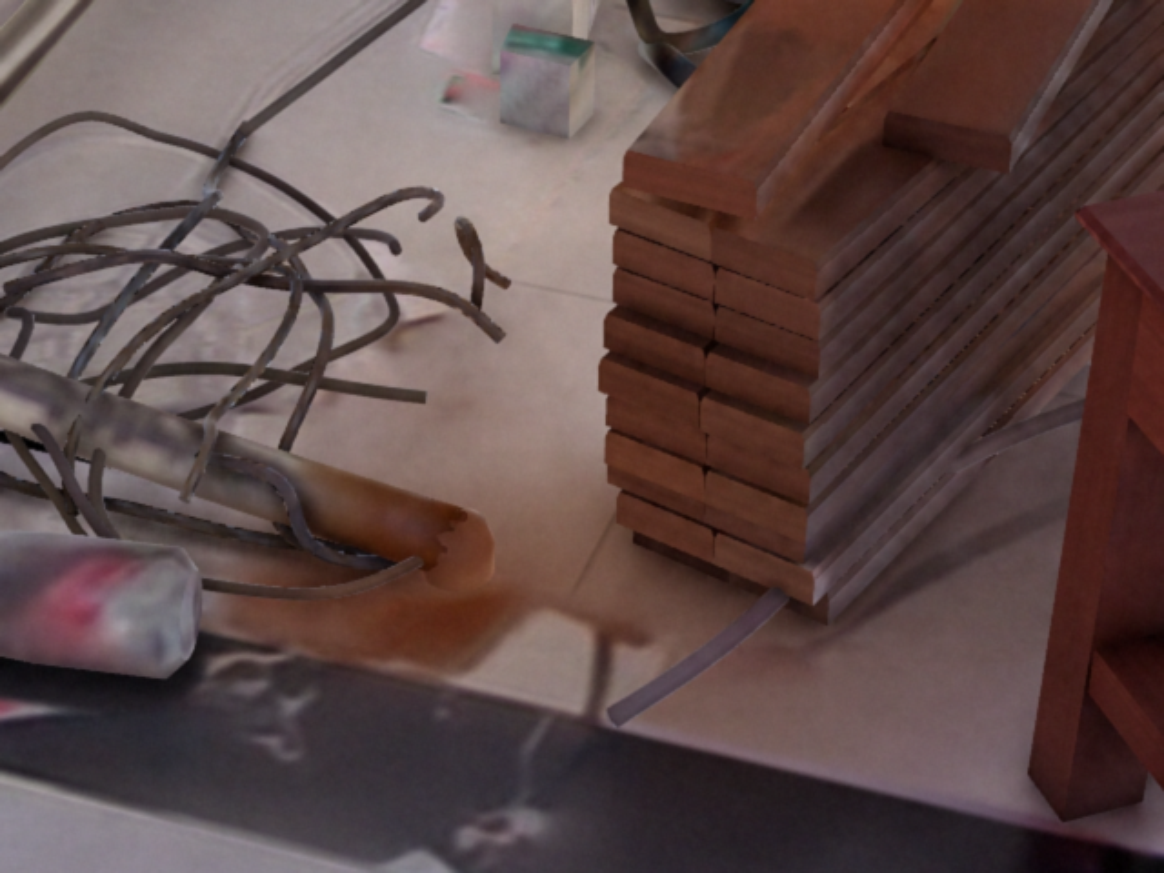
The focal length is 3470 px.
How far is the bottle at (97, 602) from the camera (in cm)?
151.0
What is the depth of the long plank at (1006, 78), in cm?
160.4
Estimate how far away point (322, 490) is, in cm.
156.7
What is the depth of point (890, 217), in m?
1.502
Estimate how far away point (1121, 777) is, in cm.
145.0
